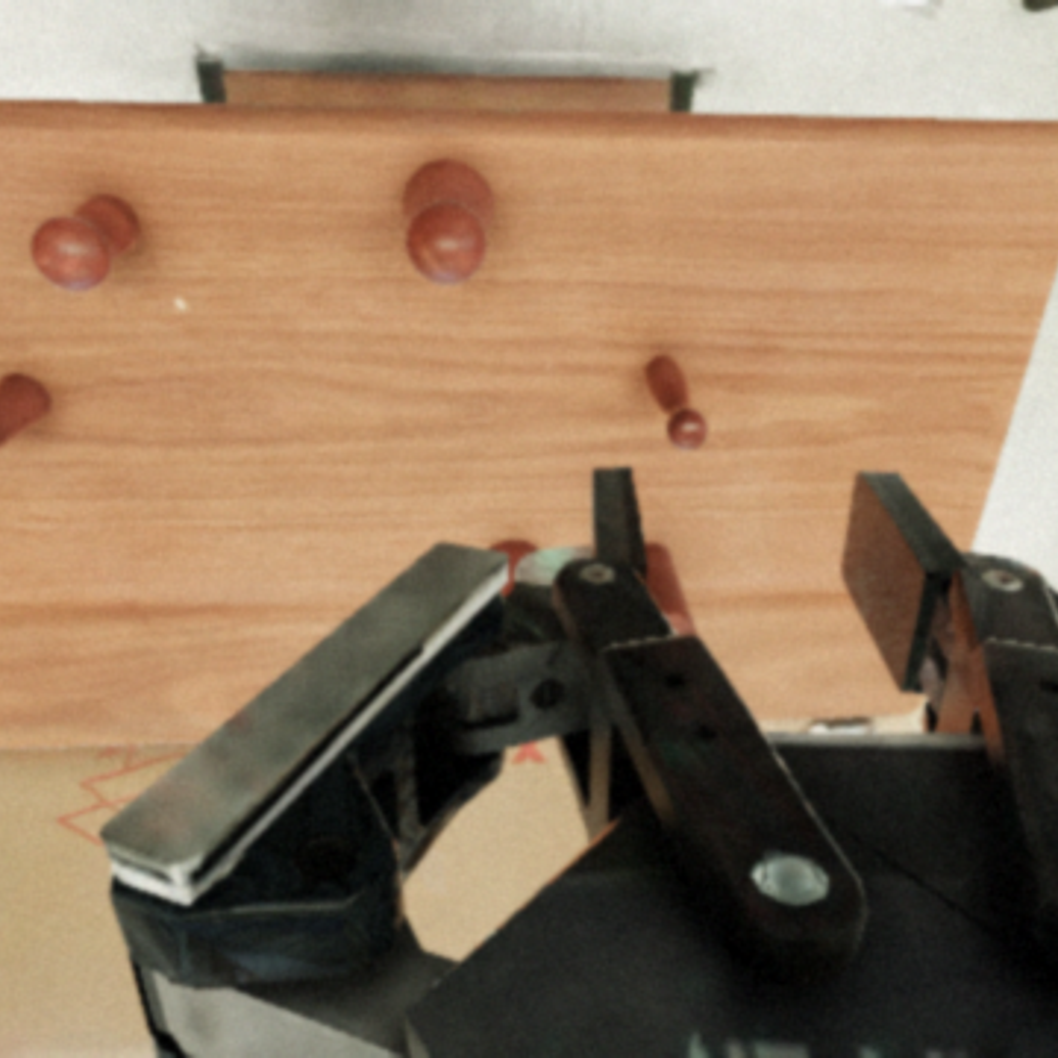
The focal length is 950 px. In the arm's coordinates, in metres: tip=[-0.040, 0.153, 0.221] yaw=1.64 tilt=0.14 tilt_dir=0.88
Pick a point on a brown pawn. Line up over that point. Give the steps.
Brown pawn: at (462, 195)
Where the gripper would land: (579, 181)
Gap right in the image ~ -0.050 m
Gap up in the image ~ 0.000 m
Image right, in the arm's axes = (cos(yaw), sin(yaw)) = (cos(1.64), sin(1.64)) = (-0.069, 0.998)
Image up, in the arm's axes = (-sin(yaw), cos(yaw)) = (-0.998, -0.069)
Move = gap right * image right + gap up * image up = -0.050 * (-0.069, 0.998) + 0.000 * (-0.998, -0.069) = (0.003, -0.050) m
Target = tip + move = (-0.040, 0.153) + (0.003, -0.050) = (-0.037, 0.103) m
Distance to move = sqrt(0.003**2 + (-0.050)**2) = 0.050 m
Lined up already (within 0.02 m)? 0.050 >= 0.02, so no
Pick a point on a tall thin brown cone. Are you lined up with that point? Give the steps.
Tall thin brown cone: at (22, 401)
Where the gripper would land: (579, 181)
Gap right in the image ~ -0.249 m
Gap up in the image ~ -0.087 m
Image right, in the arm's axes = (cos(yaw), sin(yaw)) = (cos(1.64), sin(1.64)) = (-0.069, 0.998)
Image up, in the arm's axes = (-sin(yaw), cos(yaw)) = (-0.998, -0.069)
Move = gap right * image right + gap up * image up = -0.249 * (-0.069, 0.998) + (-0.087) * (-0.998, -0.069) = (0.104, -0.242) m
Target = tip + move = (-0.040, 0.153) + (0.104, -0.242) = (0.064, -0.089) m
Distance to move = sqrt(0.104**2 + (-0.242)**2) = 0.263 m
Lined up (within 0.02 m)? 0.263 >= 0.02, so no
